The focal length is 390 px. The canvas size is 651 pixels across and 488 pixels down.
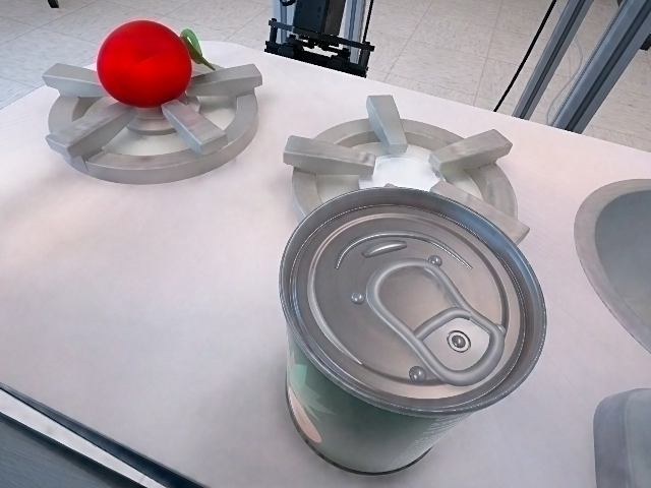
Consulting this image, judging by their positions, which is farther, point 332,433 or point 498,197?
point 498,197

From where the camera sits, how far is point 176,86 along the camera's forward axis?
237 mm

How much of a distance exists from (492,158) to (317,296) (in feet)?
0.604

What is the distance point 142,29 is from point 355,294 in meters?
0.211

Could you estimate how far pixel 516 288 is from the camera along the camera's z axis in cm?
10.8

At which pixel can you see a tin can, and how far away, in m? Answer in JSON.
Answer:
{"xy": [373, 398], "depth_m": 0.081}

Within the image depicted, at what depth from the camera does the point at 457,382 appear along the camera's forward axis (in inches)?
3.44

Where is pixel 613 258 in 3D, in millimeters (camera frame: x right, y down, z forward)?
(205, 10, 278)

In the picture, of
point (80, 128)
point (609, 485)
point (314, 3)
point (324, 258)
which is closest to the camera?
point (324, 258)

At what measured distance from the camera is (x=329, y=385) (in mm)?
92

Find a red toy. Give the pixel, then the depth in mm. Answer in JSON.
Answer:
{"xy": [127, 71], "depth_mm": 217}

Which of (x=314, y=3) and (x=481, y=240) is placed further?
(x=314, y=3)

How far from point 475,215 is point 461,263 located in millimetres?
17

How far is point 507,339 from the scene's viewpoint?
0.097 m

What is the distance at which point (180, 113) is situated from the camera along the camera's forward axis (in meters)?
0.234

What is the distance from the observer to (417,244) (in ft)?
0.376

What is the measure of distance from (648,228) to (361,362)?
0.287m

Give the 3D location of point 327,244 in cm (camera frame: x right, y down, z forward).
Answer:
(0.0, 0.0, 11.2)

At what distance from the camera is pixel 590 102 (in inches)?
16.57
